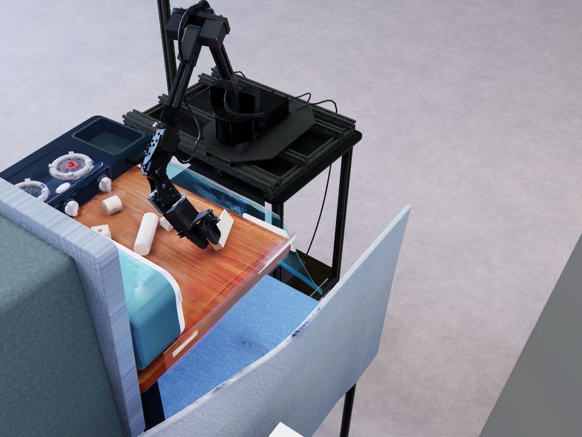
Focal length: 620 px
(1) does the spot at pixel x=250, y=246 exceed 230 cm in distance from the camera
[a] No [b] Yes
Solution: a
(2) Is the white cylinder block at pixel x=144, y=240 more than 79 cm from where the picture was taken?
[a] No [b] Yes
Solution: b
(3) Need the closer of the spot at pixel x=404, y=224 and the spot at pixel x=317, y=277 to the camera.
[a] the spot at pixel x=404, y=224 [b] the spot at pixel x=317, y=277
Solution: a
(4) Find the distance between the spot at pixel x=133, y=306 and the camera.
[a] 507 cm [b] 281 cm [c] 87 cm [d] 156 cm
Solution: c
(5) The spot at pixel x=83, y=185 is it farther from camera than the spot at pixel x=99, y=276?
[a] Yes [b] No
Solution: a
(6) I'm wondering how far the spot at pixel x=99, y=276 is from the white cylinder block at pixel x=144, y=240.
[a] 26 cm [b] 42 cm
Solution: b
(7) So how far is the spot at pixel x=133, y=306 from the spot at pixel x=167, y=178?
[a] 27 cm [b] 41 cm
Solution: a
